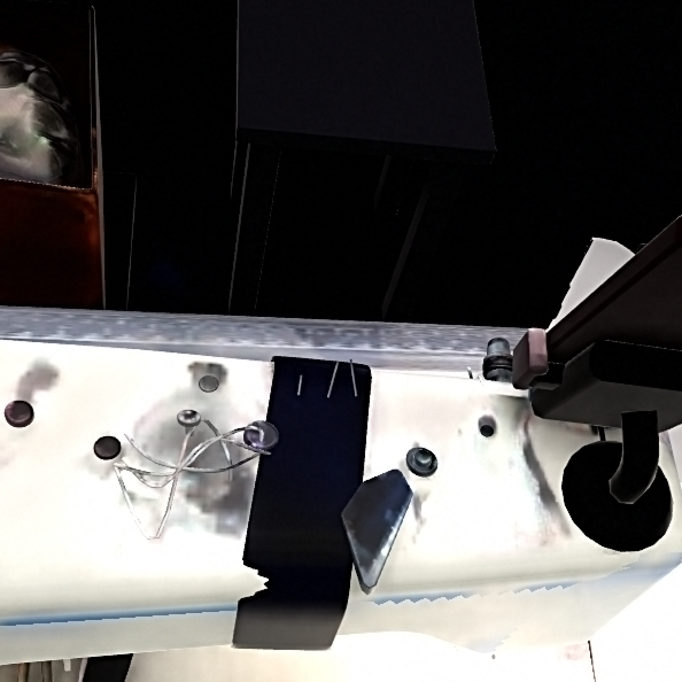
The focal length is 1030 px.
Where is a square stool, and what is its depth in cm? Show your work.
Location: (294, 61)
Edges: (235, 136), (495, 145)
Apparent size = √((495 − 235)² + (145 − 136)²) = 260 px
Actual size ≈ 30.0 cm
Distance = focal length × actual size / apparent size = 1030 × 30.0 / 260 = 118.8 cm
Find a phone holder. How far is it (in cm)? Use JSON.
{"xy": [677, 388], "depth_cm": 35.8}
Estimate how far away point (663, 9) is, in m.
2.167
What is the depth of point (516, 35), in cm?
200.1
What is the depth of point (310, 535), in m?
0.370
